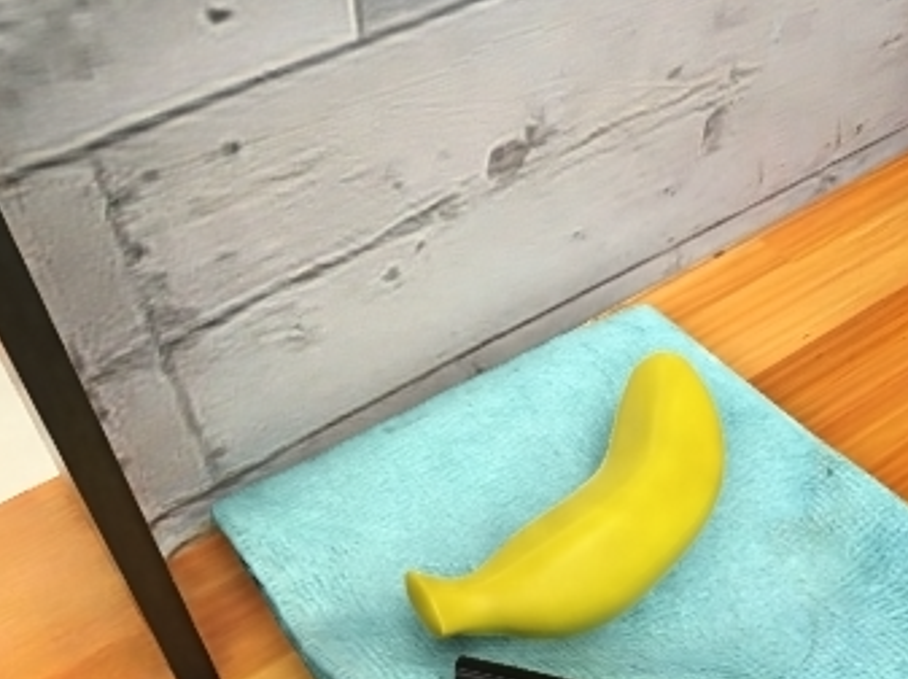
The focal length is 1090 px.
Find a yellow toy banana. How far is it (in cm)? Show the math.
Position in the image: (664, 480)
Opposite edges: (469, 635), (716, 411)
Size in the image = √((716 - 469)² + (635 - 411)²) = 333 px
Real size ≈ 8.2 cm
Distance from the camera = focal length × real size / size in the image = 1090 × 8.2 / 333 = 26.8 cm
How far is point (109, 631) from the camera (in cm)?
28.1
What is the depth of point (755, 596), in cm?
26.4
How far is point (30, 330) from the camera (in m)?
0.189
